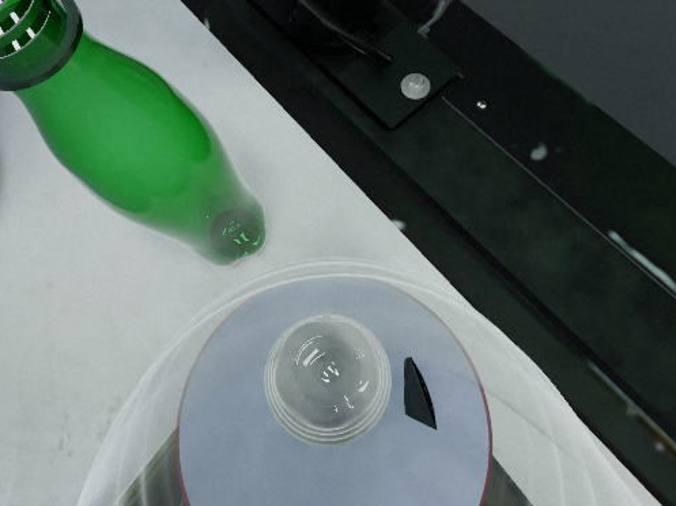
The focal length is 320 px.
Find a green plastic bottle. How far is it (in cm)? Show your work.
Pixel: (173, 143)
Edges: (49, 152), (137, 58)
Apparent size = sqrt((137 - 49)**2 + (152 - 58)**2) = 129 px
Real size ~ 4.0 cm
Distance from the camera = focal length * real size / apparent size = 320 * 4.0 / 129 = 9.9 cm
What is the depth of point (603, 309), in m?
0.204
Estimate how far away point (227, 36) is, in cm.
27.7
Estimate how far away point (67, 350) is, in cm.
22.4
